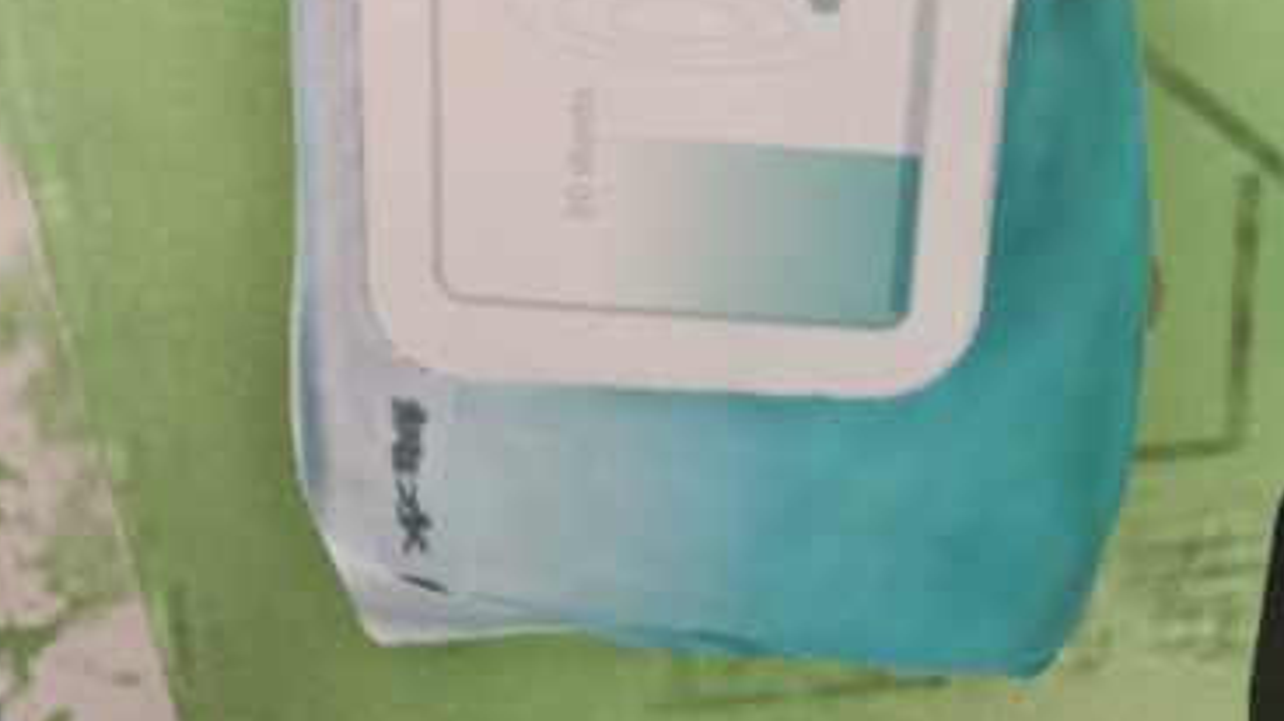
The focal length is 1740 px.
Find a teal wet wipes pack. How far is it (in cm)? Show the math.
Position in the image: (844, 372)
Endpoints: (291, 47), (1139, 47)
Span in the image = 1139 − 291 = 848 px
Real span ≈ 9.2 cm
Distance from the camera = focal length × real span / span in the image = 1740 × 9.2 / 848 = 18.9 cm
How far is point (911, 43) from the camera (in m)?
0.174
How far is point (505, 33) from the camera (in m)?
0.174
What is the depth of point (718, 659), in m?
0.249
